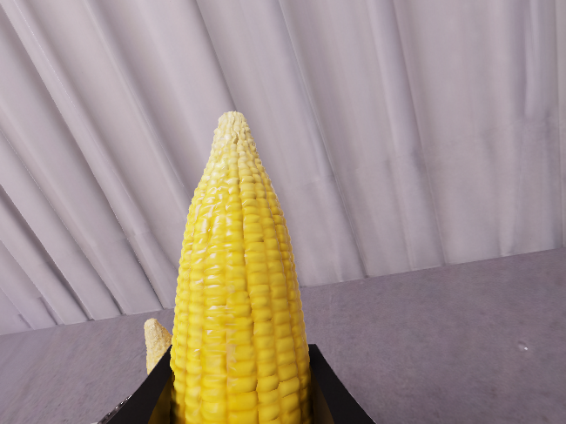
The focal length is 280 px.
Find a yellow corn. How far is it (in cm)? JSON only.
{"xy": [228, 386], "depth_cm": 8.9}
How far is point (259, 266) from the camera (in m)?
0.101
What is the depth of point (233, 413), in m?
0.087
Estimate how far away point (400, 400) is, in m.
0.327
